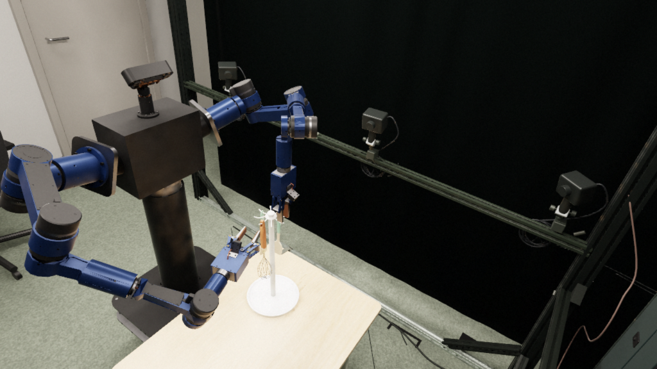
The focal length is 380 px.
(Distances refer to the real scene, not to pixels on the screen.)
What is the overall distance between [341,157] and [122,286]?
1.579 metres

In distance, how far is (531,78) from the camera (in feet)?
5.061

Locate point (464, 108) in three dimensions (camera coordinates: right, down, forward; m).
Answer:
(0.630, -0.351, 1.739)

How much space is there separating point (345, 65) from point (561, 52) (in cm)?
98.9

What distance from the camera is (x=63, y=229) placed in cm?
77.5

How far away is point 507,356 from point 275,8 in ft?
7.588

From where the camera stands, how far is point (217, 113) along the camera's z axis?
4.856ft

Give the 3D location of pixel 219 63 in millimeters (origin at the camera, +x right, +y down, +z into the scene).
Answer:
(-604, -672, 2092)

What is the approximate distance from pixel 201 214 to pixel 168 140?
163.3cm

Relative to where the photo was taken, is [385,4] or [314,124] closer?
[314,124]

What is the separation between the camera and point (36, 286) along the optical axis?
2179 millimetres

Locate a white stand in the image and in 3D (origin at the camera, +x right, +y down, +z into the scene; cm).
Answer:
(266, 293), at (-25.0, 44.0, 152.2)

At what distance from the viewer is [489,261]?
2.000 metres

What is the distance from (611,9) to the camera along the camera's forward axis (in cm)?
130.5

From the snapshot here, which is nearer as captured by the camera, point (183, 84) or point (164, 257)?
point (164, 257)

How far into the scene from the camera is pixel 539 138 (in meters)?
1.609

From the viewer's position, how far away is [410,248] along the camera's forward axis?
90.23 inches
